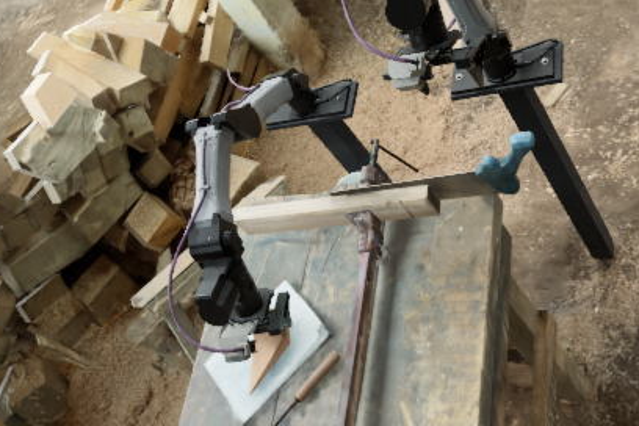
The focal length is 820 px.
I'm about to grab the wood block located at x=50, y=88. How wide is it? Tell me briefly. Answer: The wood block located at x=50, y=88: about 0.10 meters.
how far is it the wood block located at x=50, y=88 to the long light brown wooden plank located at x=407, y=207
Tell me briefly. Answer: roughly 0.90 meters
Of the wood block located at x=50, y=88 and the long light brown wooden plank located at x=407, y=207, which is a longer way from the camera? Tell me briefly. Answer: Farther: the wood block
